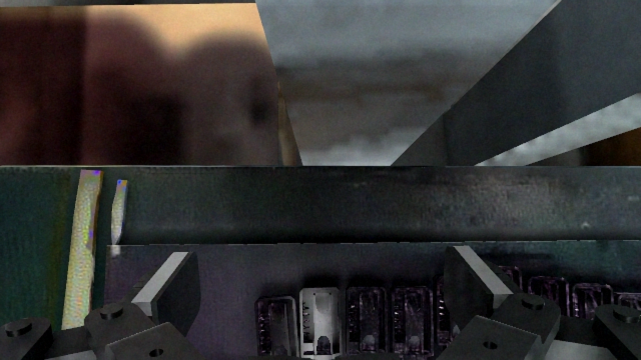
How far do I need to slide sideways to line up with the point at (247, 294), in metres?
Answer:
left by 0.033 m
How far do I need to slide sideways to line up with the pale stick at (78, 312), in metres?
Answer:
left by 0.109 m
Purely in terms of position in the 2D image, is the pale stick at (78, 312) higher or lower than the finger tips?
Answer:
lower
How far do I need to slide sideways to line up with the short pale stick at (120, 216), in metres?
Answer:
left by 0.093 m
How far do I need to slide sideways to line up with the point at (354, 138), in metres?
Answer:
right by 0.038 m
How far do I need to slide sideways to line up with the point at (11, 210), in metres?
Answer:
left by 0.147 m
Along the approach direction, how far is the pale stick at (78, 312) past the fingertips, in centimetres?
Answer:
about 3.3 cm
